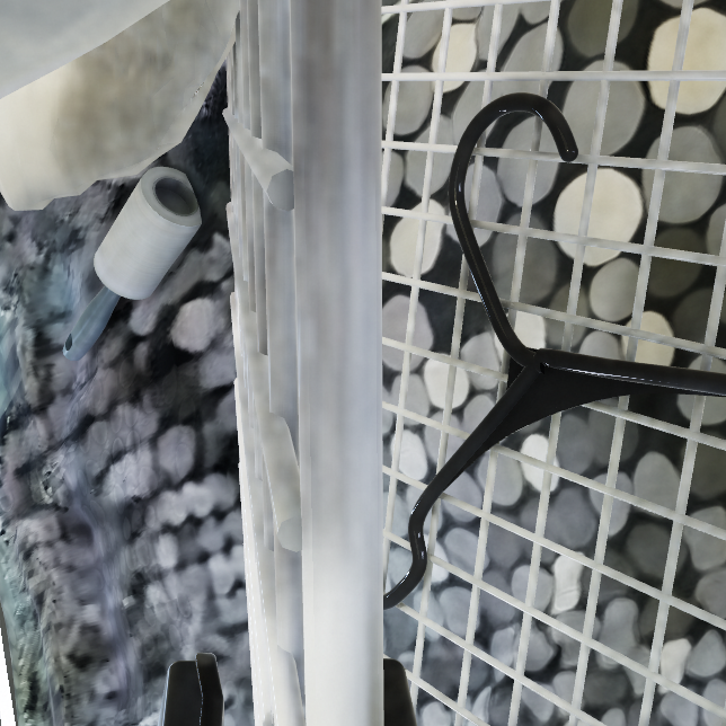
**how to center the jaws on point (240, 90)? left or right, up or down, how much
Give it in inches. Answer in a sentence.**
In the plane normal to the approach direction, the tool must move to align with point (240, 90) by 0.2 in left and 3.0 in up.

**how to center the jaws on point (115, 77)? left or right, up or down, how much
Give it in inches. Answer in a sentence.**
In the plane normal to the approach direction, the tool must move to align with point (115, 77) by 1.1 in left and 3.1 in up.

**Distance from the end of the fingers to the black coat hanger at (533, 377), please. Give it in inches. Reply in plain English.**
Distance from the fingertips to the black coat hanger at (533, 377): 10.2 in.

